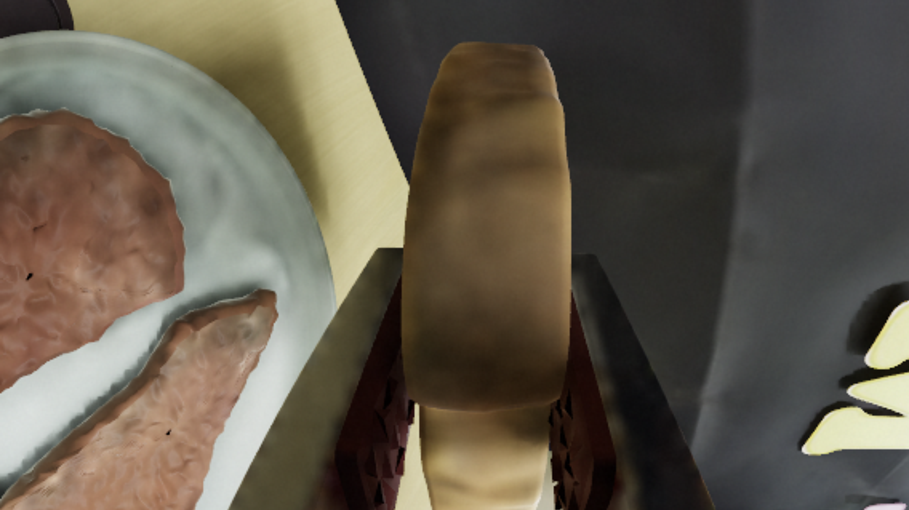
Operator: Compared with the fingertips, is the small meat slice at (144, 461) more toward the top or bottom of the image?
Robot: bottom
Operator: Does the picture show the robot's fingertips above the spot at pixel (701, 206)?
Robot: no
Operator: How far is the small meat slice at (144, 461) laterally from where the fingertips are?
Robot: left 4.9 inches
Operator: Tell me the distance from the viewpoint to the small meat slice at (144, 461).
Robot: roughly 4.7 inches
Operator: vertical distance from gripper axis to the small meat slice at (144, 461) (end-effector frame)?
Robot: down 2.9 inches
